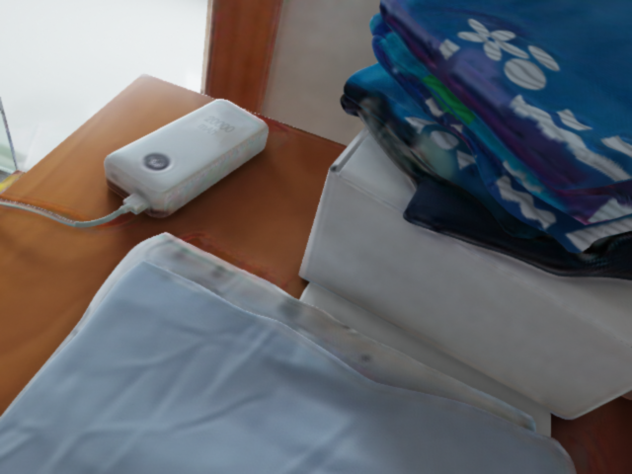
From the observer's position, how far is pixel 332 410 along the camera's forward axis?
0.280 metres

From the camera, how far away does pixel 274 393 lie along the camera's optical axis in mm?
277

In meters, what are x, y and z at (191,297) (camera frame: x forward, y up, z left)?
(0.299, -0.039, 0.080)

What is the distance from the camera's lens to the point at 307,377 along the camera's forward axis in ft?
0.952

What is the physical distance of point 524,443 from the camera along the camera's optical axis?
0.291 meters

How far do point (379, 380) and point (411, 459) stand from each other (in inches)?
2.36

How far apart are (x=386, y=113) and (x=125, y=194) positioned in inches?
8.76

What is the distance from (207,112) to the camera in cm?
45.6

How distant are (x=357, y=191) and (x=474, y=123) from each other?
0.249 ft

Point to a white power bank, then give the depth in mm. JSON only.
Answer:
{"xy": [159, 176], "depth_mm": 380}

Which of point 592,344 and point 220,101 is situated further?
point 220,101

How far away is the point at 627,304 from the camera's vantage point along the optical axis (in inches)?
10.44

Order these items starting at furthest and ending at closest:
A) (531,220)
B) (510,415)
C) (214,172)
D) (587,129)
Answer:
(214,172) > (510,415) > (531,220) > (587,129)

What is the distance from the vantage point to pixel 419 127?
10.84 inches

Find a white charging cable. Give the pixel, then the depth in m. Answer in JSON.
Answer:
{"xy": [132, 206], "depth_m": 0.365}

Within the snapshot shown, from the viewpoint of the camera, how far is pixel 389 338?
35.4 cm

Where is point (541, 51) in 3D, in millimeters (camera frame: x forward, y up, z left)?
(240, 95, -116)

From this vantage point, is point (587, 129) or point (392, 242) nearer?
point (587, 129)

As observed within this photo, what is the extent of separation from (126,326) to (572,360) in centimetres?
26.5
